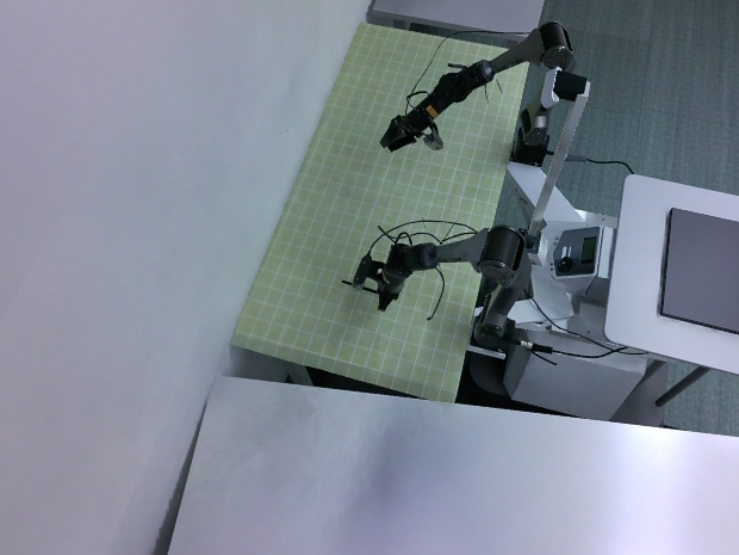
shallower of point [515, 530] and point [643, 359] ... point [515, 530]
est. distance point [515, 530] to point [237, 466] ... 2.1 feet
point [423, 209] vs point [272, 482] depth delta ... 1.0 feet
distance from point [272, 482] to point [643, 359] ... 3.5 feet
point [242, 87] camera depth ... 4.1 feet
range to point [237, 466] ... 4.5 feet
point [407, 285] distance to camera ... 5.2 feet
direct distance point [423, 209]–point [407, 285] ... 0.8 feet
